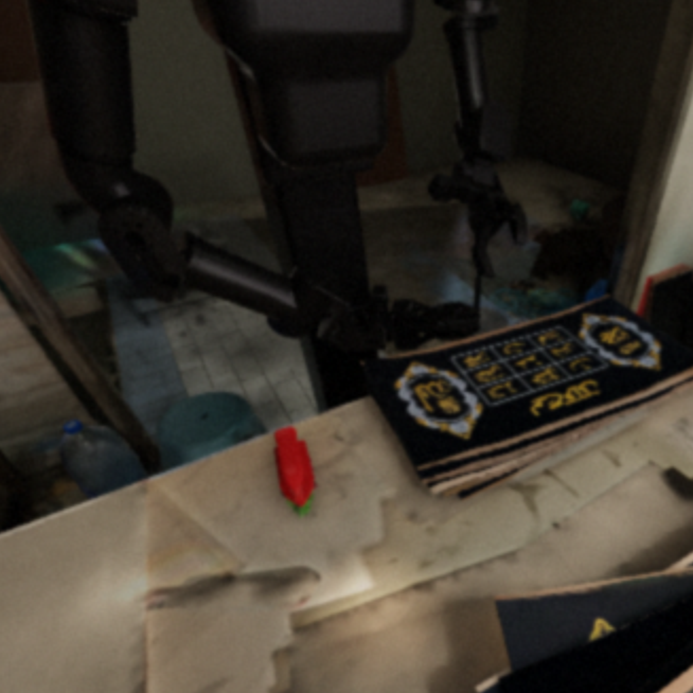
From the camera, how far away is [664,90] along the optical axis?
131.8 centimetres

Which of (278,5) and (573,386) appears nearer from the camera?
(278,5)

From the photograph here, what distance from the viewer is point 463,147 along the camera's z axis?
1041 mm

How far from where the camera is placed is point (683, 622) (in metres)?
0.289

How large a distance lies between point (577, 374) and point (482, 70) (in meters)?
0.665

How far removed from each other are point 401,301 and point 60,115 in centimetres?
50.2

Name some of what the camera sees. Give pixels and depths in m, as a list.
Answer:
- red brush (299, 486): 0.602 m
- black calligraphy panel (624, 348): 0.732 m

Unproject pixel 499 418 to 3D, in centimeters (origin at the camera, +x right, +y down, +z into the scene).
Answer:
(25.1, 11.8, 65.3)

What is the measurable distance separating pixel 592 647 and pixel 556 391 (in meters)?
0.450

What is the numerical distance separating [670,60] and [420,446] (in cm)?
149.5

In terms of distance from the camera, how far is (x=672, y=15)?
49.28 inches

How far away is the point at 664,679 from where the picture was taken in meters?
0.259

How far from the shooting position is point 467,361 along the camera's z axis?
783 millimetres

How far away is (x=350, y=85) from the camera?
2.259 ft

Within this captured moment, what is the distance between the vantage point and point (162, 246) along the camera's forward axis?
0.718m

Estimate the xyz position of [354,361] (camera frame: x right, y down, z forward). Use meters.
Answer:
(0.062, 0.053, 1.116)
